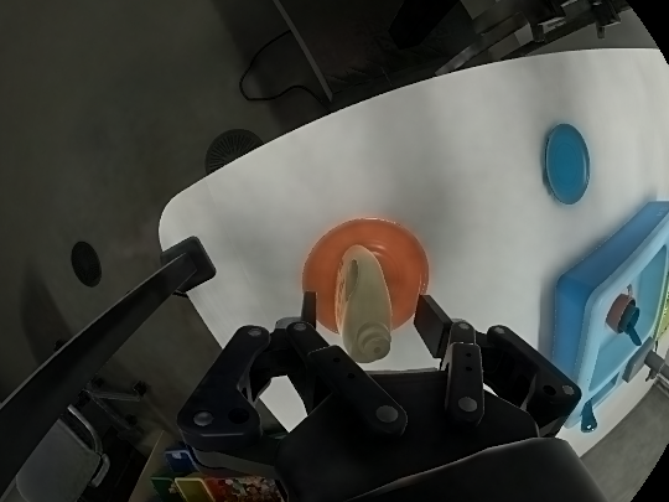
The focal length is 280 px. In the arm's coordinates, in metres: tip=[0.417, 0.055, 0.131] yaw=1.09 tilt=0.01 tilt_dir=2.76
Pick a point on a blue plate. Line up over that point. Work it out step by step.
Blue plate: at (565, 160)
Where the gripper would land: (356, 276)
Error right in the picture ≈ 0.266 m
Error up in the picture ≈ 0.130 m
Picture right, in the arm's axes = (cos(yaw), sin(yaw)) = (cos(1.09), sin(1.09)) = (0.462, 0.887)
Picture up, in the arm's axes = (-sin(yaw), cos(yaw)) = (-0.887, 0.462)
Move = error right × picture right + error up × picture up = 0.266 × (0.462, 0.887) + 0.130 × (-0.887, 0.462) = (0.008, 0.296) m
Goal = tip + move = (0.417, 0.055) + (0.008, 0.296) = (0.425, 0.351) m
Distance to move = √(0.008² + 0.296²) = 0.296 m
Lined up already (within 0.02 m)? 0.296 ≥ 0.02, so no
